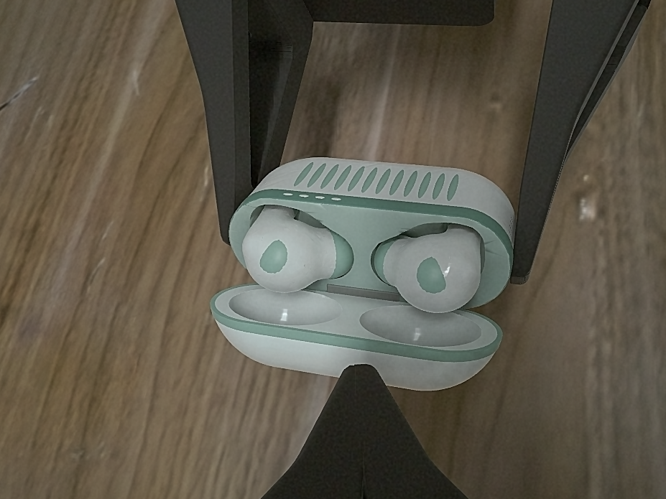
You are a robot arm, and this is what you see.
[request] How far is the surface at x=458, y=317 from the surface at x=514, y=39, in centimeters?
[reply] 16.2
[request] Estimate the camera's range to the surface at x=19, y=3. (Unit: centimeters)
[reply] 33.4
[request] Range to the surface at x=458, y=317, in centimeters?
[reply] 15.0
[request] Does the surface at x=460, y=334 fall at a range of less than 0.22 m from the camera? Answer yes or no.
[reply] Yes.
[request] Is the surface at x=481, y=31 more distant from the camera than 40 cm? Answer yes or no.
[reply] No.
